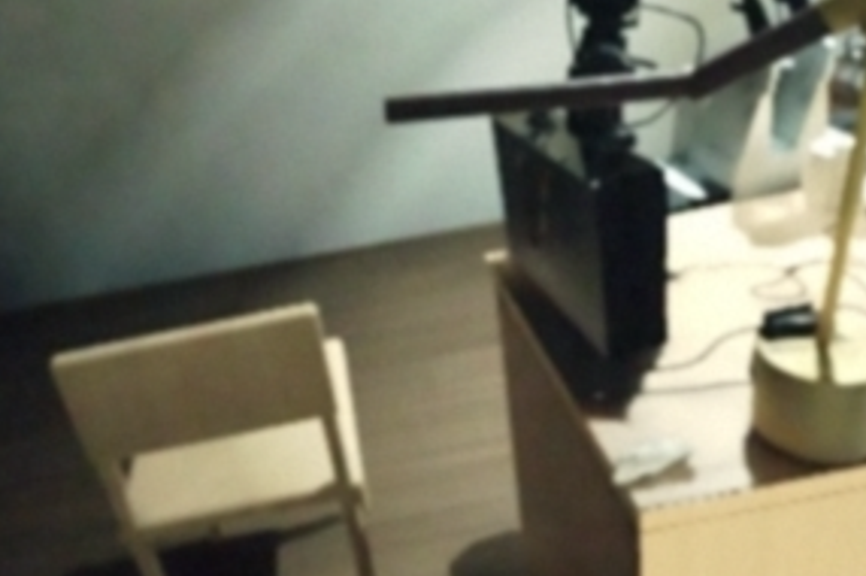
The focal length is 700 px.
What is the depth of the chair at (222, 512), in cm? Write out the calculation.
Actual size ≈ 41.3 cm
Opposite edges: (118, 534), (362, 483)
Size in pixels = √((362 - 118)² + (534 - 483)²) = 249 px
Depth = focal length × actual size / size in pixels = 700 × 41.3 / 249 = 116.1 cm
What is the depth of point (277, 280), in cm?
280.9
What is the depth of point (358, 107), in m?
2.655
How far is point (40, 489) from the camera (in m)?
1.968
